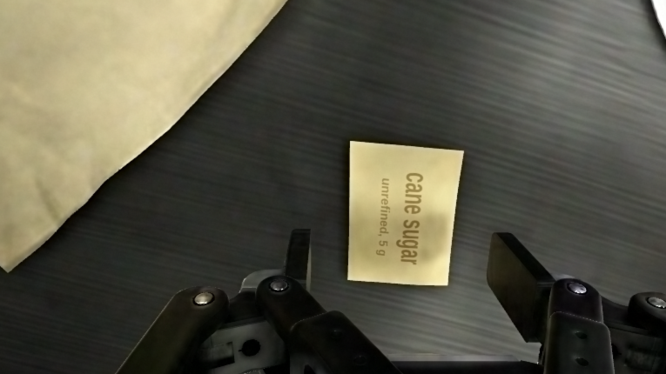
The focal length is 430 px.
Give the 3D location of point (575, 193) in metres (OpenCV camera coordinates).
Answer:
(0.106, 0.003, 0.186)

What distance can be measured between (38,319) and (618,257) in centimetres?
26.5

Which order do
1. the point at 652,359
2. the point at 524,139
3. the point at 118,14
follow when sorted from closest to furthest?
the point at 652,359, the point at 118,14, the point at 524,139

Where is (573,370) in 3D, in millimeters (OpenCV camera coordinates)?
(45, 35, 82)

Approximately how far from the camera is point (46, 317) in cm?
20.1

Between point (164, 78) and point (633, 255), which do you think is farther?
point (633, 255)

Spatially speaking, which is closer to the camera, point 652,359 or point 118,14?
point 652,359

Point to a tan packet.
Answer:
(393, 214)

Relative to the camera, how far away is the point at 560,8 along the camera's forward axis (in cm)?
16.0

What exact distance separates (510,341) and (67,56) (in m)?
0.227

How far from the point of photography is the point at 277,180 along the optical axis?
181 mm

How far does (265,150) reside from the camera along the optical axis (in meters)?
0.177

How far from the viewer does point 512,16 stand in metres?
0.160

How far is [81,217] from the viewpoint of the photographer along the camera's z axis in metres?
0.185

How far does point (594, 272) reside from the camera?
0.653ft

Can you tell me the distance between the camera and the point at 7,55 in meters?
0.159

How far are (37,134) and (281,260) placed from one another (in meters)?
0.109

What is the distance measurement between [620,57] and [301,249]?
14.5 cm
